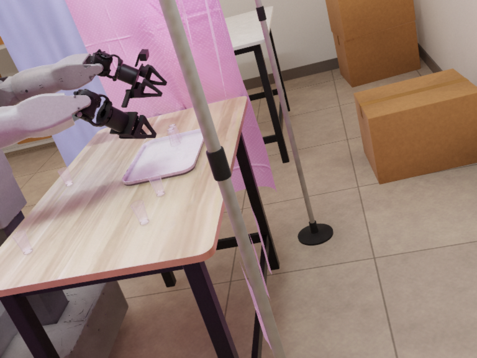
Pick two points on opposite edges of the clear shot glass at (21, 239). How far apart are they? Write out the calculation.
Physical span ≈ 6.0 cm
Edge pixels: (17, 231), (28, 253)
Span in the image = √((28 - 17)² + (253 - 231)²) = 25 px
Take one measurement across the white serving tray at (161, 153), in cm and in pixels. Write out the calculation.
Physical span ≈ 23.1 cm
Edge pixels: (129, 165), (201, 149)
Span in the image = √((201 - 129)² + (165 - 149)²) = 74 px
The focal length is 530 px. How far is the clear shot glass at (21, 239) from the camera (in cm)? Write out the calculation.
Distance = focal length × physical span / span in the image = 530 × 6.0 / 25 = 127.2 cm
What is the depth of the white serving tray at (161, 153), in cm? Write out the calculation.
Distance = focal length × physical span / span in the image = 530 × 23.1 / 74 = 165.4 cm
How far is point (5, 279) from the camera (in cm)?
122.8
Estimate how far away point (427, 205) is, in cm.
235.8
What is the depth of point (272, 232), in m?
2.50
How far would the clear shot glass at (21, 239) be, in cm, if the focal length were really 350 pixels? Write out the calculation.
Distance = focal length × physical span / span in the image = 350 × 6.0 / 25 = 84.0 cm
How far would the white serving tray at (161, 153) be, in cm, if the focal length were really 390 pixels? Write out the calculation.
Distance = focal length × physical span / span in the image = 390 × 23.1 / 74 = 121.7 cm
